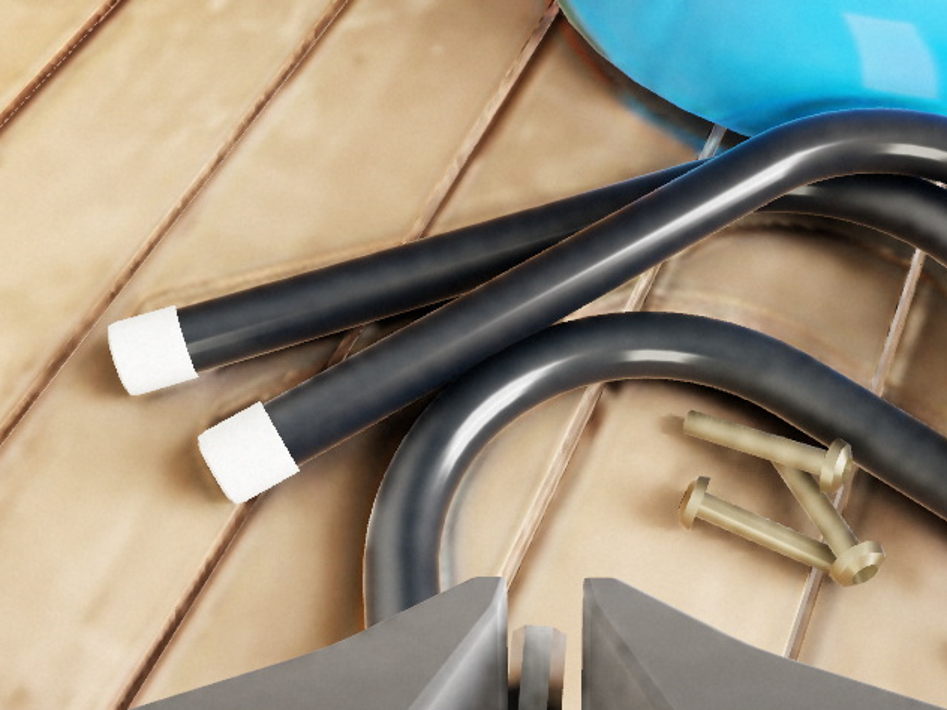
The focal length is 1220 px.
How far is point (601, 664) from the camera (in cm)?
6.9
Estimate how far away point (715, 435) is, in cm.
22.5
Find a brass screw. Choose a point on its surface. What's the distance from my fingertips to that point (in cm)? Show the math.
Where the fingertips would meet: pixel (544, 654), depth: about 9.6 cm
Brass screw: pixel (721, 510), depth: about 21.5 cm
Forward = object depth - fingertip depth = 21.5 - 9.6 = 11.9 cm
Right of the fingertips: about 3.1 cm
Down from the fingertips: about 0.3 cm
Straight-line distance = sqrt(forward^2 + right^2 + down^2) = sqrt(11.9^2 + 3.1^2 + 0.3^2) = 12.3 cm
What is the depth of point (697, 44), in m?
0.258
